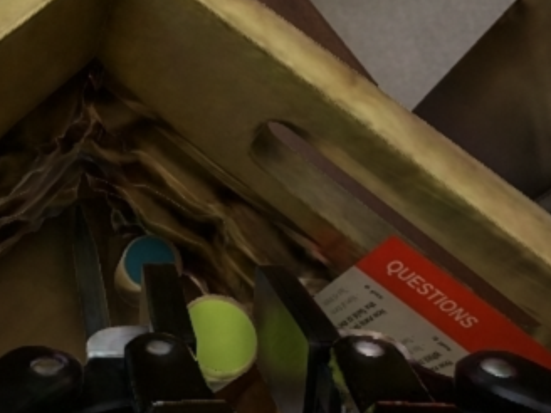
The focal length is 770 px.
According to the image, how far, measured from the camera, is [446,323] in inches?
7.49

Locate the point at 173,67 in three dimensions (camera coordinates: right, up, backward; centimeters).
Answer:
(-2.5, 3.4, -18.4)

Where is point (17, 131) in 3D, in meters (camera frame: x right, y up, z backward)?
(-0.065, 0.019, -0.183)

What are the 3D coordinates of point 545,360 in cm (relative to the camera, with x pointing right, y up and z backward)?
(5.3, -3.2, -18.1)

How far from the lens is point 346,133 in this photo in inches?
6.62

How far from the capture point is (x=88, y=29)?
18.1 cm

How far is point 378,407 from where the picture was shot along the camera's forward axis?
0.11m

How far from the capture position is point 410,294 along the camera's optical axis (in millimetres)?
190

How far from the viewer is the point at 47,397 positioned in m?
0.11

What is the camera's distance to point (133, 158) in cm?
21.1

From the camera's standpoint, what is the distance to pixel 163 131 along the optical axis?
20.5 cm

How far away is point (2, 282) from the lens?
22.9 centimetres
